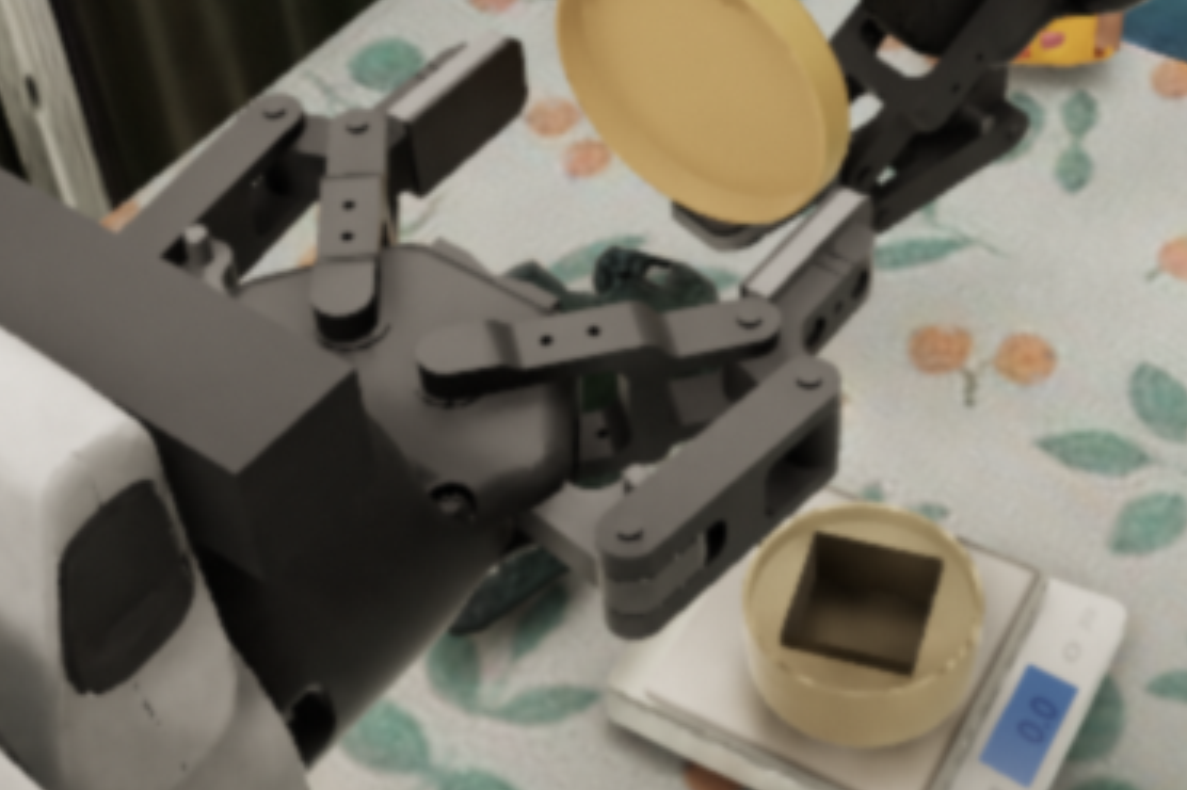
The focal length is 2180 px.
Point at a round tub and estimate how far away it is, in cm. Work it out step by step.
Position in the image: (814, 628)
Edges: (863, 502), (863, 748)
Apparent size = 748 - 502 = 246 px
Real size: about 7.2 cm
Depth = focal length * real size / apparent size = 2180 * 7.2 / 246 = 63.8 cm
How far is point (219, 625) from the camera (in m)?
0.34
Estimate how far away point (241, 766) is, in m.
0.35
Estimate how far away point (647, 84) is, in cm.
50.9
